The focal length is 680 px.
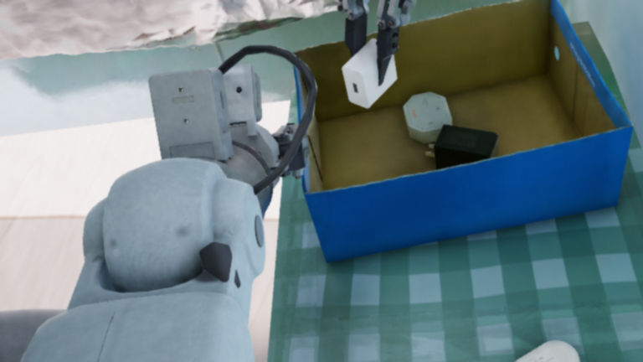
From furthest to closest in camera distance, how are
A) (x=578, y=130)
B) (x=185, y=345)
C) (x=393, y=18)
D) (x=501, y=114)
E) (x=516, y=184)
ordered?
(x=501, y=114) → (x=578, y=130) → (x=516, y=184) → (x=393, y=18) → (x=185, y=345)

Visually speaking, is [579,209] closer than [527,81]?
Yes

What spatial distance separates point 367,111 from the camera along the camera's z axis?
88.3 centimetres

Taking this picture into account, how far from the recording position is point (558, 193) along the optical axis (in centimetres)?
68.7

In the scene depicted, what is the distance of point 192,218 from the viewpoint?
0.36m

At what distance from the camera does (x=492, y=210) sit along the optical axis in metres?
0.70

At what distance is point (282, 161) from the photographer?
1.346 ft

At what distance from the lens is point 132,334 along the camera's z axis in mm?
297

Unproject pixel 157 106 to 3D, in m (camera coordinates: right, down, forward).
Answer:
(-0.105, -0.048, 0.437)

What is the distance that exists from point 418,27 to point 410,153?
14.9cm

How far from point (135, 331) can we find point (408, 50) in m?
0.60

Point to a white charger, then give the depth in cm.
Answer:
(357, 85), 67.5 cm

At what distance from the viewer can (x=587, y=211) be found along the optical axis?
714mm

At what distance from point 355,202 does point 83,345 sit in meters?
0.40

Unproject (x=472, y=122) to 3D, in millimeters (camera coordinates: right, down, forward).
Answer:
(184, -71, 832)

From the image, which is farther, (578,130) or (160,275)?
(578,130)

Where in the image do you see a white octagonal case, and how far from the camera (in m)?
(424, 124), 0.817 m

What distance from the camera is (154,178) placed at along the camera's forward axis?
37.2 cm
